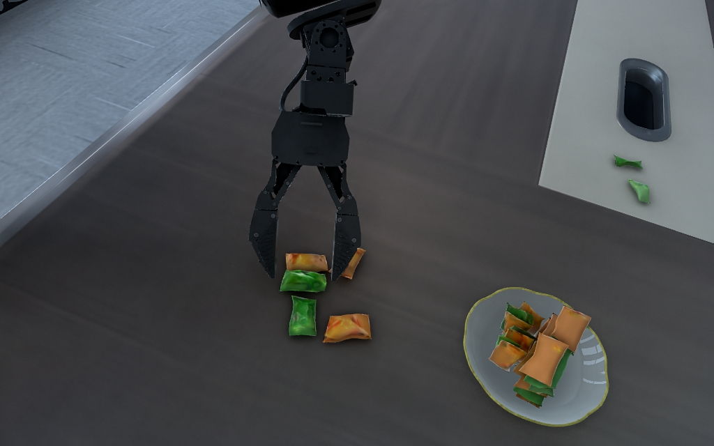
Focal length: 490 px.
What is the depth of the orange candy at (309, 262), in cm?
59.8
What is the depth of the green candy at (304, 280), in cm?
56.8
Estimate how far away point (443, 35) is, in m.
0.982
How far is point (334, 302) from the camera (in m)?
0.564
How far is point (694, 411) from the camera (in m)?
0.521
